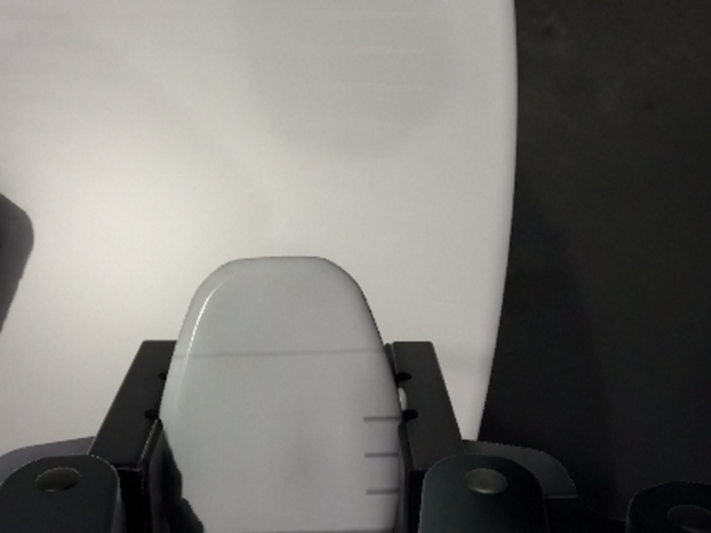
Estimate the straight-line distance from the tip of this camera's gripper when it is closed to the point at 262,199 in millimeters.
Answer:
114

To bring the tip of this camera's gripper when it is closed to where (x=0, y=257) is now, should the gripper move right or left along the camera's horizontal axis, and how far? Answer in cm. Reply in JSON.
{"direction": "left", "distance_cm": 8.7}

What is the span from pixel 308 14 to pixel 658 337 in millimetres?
1160

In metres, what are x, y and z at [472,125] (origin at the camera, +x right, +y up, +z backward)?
(0.032, 0.039, -0.243)

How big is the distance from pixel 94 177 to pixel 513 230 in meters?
1.124

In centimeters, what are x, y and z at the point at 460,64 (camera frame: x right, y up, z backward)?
(3.0, 5.7, -24.6)

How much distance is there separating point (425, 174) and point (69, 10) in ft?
0.366

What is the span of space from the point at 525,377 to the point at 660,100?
1.556 feet

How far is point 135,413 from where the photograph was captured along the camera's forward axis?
0.105m

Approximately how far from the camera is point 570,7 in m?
1.370

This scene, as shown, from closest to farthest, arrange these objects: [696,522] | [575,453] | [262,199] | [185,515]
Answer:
1. [696,522]
2. [185,515]
3. [262,199]
4. [575,453]

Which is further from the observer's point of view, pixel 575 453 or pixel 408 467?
pixel 575 453

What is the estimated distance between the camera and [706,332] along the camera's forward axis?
1.300m

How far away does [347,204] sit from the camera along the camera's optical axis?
0.239 metres

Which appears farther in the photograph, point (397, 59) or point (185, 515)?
point (397, 59)

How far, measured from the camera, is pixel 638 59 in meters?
1.359

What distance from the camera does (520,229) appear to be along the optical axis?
4.325 ft

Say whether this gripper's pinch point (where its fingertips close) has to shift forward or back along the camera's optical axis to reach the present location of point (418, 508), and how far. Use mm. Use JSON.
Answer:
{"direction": "back", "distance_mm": 37}

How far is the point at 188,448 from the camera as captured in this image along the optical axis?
0.102 meters

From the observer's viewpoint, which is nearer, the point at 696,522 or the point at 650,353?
the point at 696,522

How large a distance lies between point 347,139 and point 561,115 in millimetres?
1164

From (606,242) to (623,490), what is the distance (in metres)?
0.362

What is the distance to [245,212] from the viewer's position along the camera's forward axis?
0.779 feet

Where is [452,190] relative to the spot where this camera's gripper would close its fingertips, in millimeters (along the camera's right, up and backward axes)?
(36, 41, -108)

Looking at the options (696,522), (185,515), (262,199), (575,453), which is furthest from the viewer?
(575,453)

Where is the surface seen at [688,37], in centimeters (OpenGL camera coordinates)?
(51.6, 35.5, -136.5)

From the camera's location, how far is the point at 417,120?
24.3 cm
